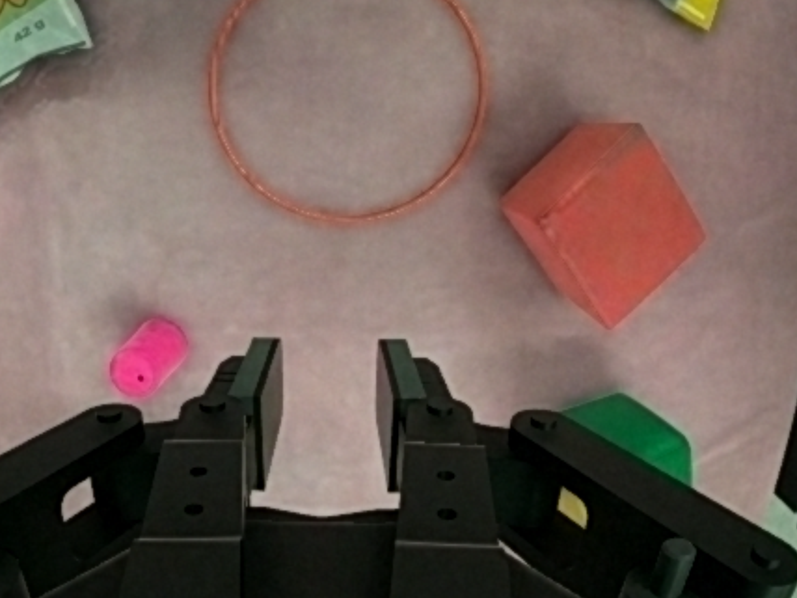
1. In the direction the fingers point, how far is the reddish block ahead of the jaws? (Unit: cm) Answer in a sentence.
Along the tool axis, the reddish block sits beyond the tool tip by 11.5 cm.
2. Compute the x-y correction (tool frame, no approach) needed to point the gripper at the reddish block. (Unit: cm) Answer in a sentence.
The end effector points straight at the reddish block after shifting 11.6 cm to the right and 1.4 cm up.
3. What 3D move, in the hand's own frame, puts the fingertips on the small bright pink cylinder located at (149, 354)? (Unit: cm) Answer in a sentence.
Move 9.2 cm to the left, 5.0 cm down and 14.3 cm forward.
